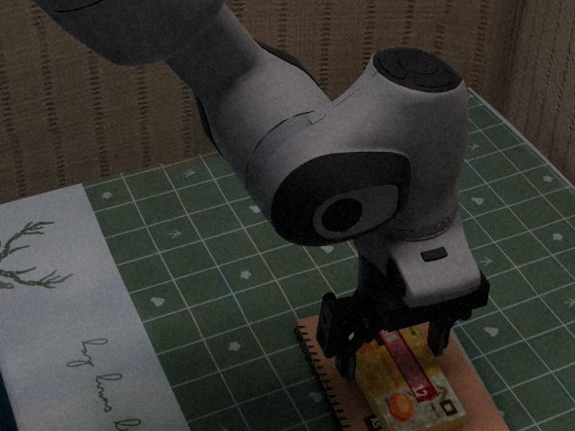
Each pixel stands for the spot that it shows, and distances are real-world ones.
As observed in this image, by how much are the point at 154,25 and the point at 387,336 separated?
526 mm

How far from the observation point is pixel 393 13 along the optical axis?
1.579 m

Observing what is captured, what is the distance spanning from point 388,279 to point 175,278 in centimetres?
34.7

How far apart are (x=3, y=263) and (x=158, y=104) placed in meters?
0.510

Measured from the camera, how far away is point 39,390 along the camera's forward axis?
3.423 feet

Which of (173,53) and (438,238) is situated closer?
(173,53)

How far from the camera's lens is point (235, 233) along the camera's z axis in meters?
1.211

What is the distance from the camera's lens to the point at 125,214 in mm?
1241

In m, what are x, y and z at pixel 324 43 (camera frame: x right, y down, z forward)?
(0.057, -0.264, 1.597)

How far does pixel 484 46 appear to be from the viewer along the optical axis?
1646mm

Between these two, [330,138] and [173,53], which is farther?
[330,138]

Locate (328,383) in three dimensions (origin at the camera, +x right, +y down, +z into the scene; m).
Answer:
(0.040, 0.165, 1.025)

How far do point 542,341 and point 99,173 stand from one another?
0.870 metres

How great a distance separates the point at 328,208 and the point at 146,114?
92.6 cm

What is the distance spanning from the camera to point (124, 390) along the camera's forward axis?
104.0 cm

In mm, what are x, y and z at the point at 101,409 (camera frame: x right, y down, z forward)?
(-178, 187, 1023)

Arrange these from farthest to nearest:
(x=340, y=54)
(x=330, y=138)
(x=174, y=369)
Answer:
1. (x=340, y=54)
2. (x=174, y=369)
3. (x=330, y=138)

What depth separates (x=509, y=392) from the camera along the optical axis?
1021 millimetres

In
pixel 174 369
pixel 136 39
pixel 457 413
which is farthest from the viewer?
pixel 174 369

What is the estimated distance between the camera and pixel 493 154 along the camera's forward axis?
1313mm

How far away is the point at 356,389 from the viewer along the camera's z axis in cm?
101.8

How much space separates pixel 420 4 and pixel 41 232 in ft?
2.262

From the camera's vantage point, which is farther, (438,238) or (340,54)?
(340,54)
